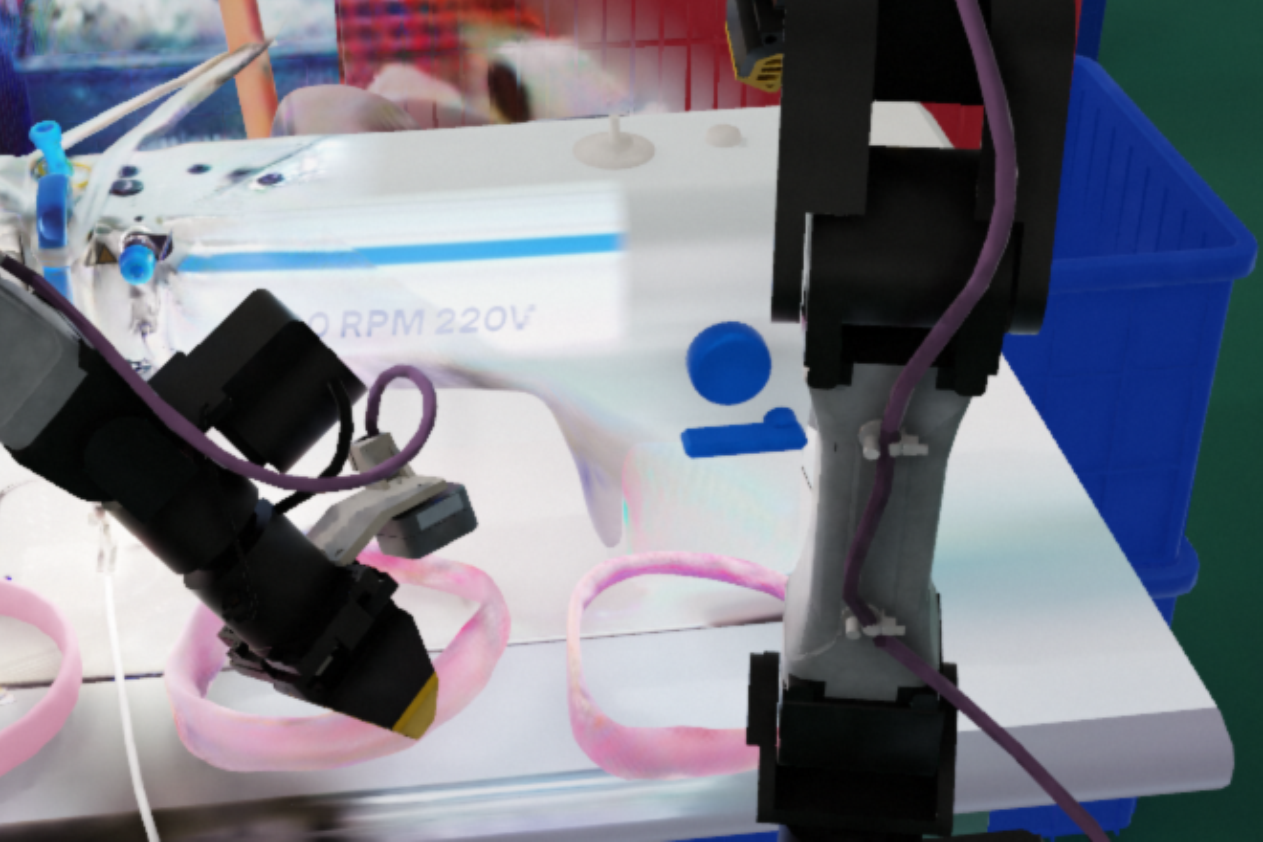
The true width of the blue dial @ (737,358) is 4.4 cm.
